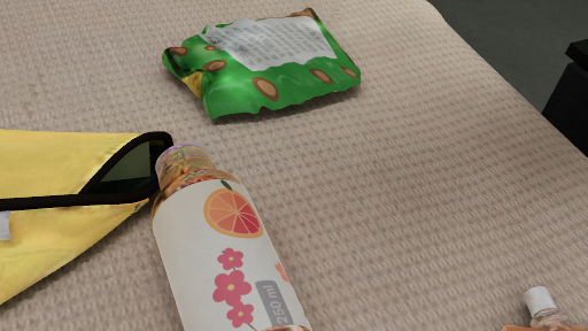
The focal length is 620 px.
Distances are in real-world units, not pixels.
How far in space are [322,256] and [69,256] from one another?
0.557 ft

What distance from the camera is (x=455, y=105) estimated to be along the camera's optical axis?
58.8 cm

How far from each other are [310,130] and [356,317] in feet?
0.601

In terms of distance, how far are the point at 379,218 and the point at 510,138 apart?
0.563 feet

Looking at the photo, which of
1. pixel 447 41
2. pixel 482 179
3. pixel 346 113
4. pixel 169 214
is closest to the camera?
pixel 169 214

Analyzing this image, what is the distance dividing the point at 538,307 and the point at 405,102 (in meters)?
0.234

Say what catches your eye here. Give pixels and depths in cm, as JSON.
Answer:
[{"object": "green snack packet", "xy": [269, 56], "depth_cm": 55.1}]

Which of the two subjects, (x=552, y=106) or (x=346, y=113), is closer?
(x=346, y=113)

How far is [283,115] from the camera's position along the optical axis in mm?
545

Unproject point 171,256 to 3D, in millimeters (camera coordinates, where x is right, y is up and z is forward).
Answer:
(-72, -54, 367)

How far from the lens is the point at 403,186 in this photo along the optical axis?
1.647 feet

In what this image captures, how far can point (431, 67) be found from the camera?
628 millimetres

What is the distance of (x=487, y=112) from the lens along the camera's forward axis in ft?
1.926

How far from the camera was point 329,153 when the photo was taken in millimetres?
518

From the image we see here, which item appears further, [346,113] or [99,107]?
[346,113]

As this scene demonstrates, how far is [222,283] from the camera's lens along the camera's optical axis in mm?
339

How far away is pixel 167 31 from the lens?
613 millimetres

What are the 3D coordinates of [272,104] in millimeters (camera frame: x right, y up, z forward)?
(-18, 53, 532)
